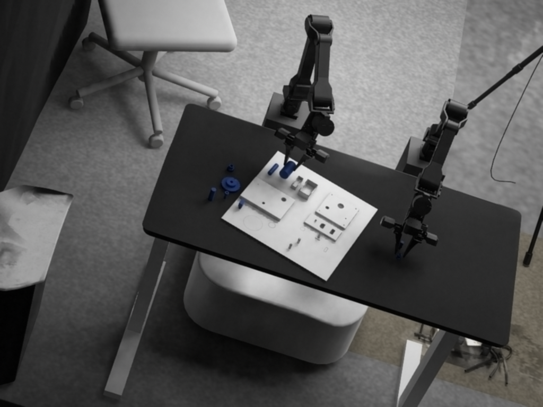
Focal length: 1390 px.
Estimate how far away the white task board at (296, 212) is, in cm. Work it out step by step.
Actual size ≈ 38.1 cm
Edge pixels: (249, 184), (351, 245)
Apparent size = sqrt((351 - 249)^2 + (245 - 184)^2) = 119 px
Distance from the camera = focal length * actual size / apparent size = 1390 * 38.1 / 119 = 445.0 cm
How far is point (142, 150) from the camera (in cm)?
566.8
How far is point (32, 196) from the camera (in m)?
4.554
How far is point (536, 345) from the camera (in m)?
5.517
